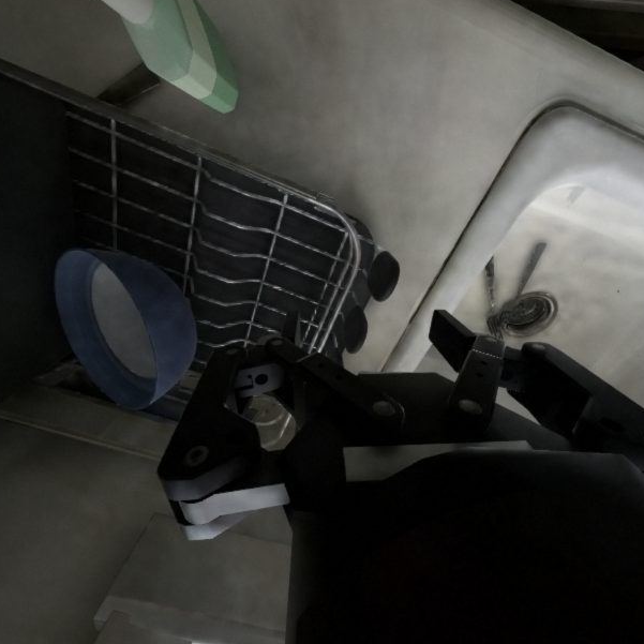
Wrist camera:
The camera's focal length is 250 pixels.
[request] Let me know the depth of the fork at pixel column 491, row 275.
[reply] Somewhere near 49.5 centimetres.
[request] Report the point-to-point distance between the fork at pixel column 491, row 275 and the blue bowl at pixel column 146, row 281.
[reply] Approximately 57.1 centimetres.
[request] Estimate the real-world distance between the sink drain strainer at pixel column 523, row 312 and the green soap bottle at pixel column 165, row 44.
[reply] I get 70.7 centimetres.
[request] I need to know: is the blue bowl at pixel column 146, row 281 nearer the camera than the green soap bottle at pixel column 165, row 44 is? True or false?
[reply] false
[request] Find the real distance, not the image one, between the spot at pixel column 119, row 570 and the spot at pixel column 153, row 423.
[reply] roughly 18.8 centimetres
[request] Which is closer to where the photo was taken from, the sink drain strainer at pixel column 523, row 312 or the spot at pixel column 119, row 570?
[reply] the spot at pixel column 119, row 570
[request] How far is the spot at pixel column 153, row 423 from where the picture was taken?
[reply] Its depth is about 44.0 centimetres.
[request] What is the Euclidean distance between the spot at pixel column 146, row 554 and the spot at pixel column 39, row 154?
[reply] Approximately 44.0 centimetres.
